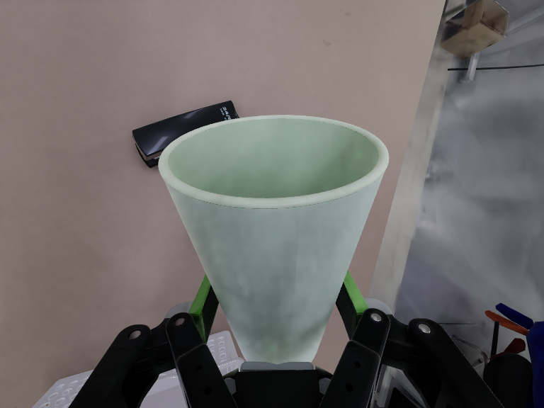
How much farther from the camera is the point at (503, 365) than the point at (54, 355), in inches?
37.7 in
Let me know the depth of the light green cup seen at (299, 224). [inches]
2.4 in
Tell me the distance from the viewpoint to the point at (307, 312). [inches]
3.9 in
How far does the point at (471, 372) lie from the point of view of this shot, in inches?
3.1 in
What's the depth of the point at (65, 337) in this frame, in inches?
9.9 in
